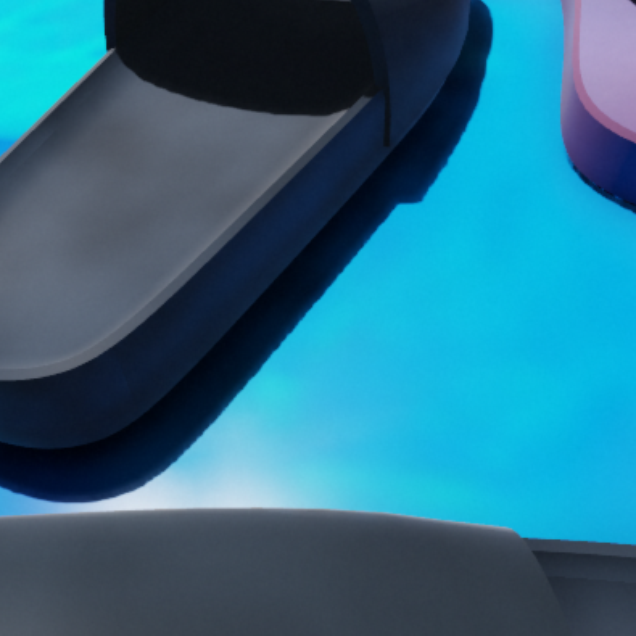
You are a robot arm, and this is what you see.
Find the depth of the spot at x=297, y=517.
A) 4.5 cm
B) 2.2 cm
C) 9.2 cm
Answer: C)
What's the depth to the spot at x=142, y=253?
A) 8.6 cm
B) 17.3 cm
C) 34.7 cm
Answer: B)
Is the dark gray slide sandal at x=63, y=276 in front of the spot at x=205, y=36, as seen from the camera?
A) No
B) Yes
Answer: B)
